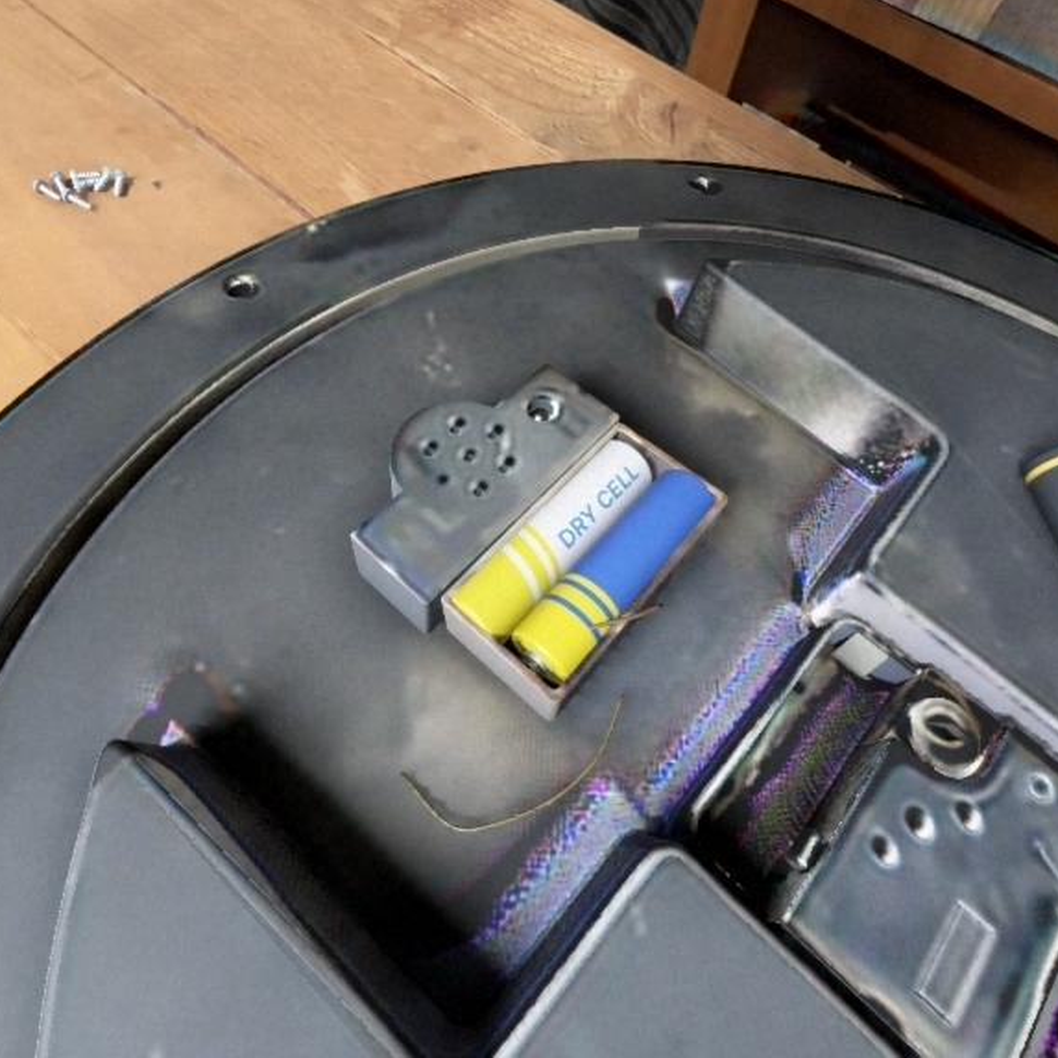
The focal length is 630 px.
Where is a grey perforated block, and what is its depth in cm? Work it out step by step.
Location: (456, 506)
Edges: (397, 432), (644, 614)
Size in pixels = √((644 - 397)² + (614 - 432)²) = 307 px
True size ≈ 6.0 cm
Depth = focal length · true size / size in pixels = 630 · 6.0 / 307 = 12.3 cm
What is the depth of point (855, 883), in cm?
9.6
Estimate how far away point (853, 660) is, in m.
0.123
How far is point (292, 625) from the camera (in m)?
0.123
